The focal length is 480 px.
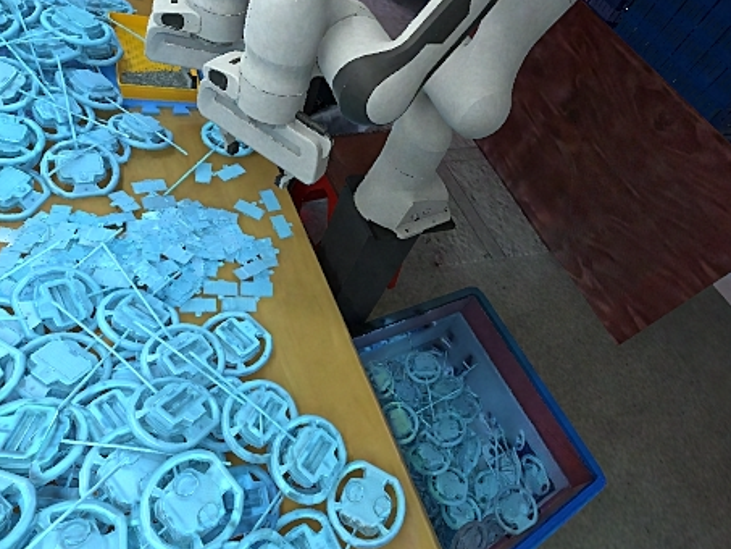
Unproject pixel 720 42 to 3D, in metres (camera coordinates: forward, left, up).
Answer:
(1.595, -1.293, 0.841)

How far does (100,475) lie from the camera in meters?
0.56

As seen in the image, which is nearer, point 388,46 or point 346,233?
point 388,46

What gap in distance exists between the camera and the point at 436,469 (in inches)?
48.60

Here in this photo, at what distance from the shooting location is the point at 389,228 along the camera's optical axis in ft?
3.24

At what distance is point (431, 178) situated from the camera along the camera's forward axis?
3.055 feet

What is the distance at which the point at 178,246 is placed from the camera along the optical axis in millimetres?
811

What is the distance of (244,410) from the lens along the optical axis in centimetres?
66.1

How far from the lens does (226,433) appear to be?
25.20 inches

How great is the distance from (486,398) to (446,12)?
1230 mm

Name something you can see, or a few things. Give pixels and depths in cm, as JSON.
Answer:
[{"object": "light blue steering wheel", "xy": [359, 512], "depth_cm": 65.7}]

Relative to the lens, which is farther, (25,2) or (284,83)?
(25,2)

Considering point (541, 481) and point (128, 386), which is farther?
point (541, 481)

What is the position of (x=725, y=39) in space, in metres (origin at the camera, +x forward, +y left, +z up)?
(1.580, -1.300, 0.846)

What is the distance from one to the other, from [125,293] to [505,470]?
3.813ft

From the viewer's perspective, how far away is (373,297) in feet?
4.11

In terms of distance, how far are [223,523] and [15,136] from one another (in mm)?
653

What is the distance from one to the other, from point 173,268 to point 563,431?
41.95 inches
